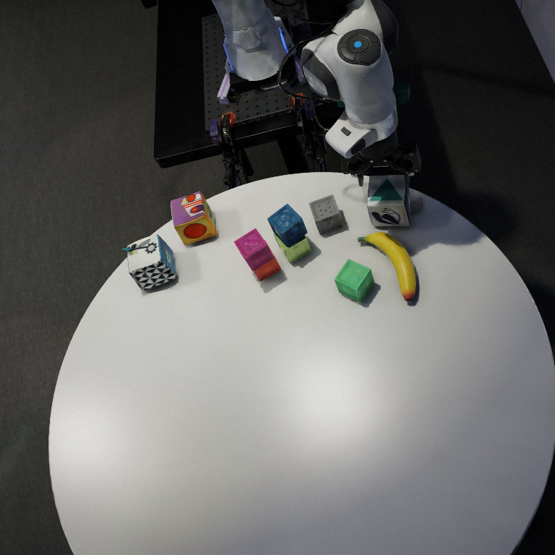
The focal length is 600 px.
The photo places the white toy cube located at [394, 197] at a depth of 1.22 metres.
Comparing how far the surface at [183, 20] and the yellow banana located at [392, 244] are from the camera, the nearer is the yellow banana located at [392, 244].
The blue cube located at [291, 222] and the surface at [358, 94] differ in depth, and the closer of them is the surface at [358, 94].
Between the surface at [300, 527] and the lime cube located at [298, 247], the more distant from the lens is the lime cube located at [298, 247].
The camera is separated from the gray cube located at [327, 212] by 1.28 metres.
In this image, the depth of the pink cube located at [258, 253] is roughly 1.22 metres.
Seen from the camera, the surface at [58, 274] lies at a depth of 2.48 metres.
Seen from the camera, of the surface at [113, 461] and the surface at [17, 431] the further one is the surface at [17, 431].
